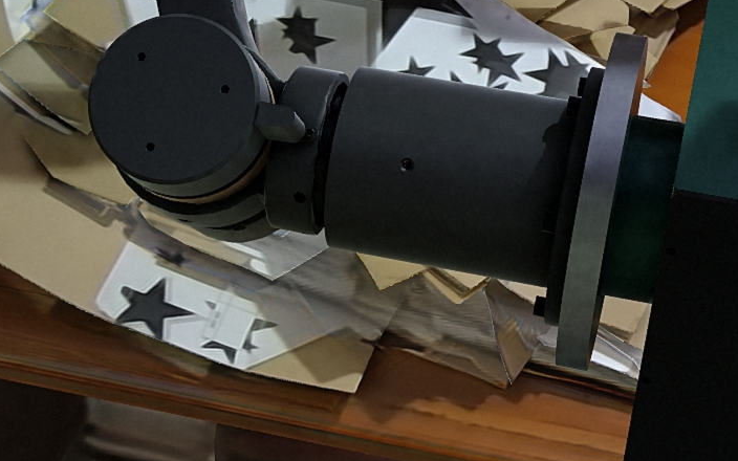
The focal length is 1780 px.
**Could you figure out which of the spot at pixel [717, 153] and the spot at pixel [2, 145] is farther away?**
the spot at pixel [2, 145]

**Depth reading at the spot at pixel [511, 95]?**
87.1 cm

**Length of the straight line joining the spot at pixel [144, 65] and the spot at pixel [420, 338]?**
54.0 cm

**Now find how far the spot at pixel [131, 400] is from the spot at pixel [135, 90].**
52.1 cm

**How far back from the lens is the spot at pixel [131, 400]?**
132.7 cm

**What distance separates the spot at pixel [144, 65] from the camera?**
85.1 cm

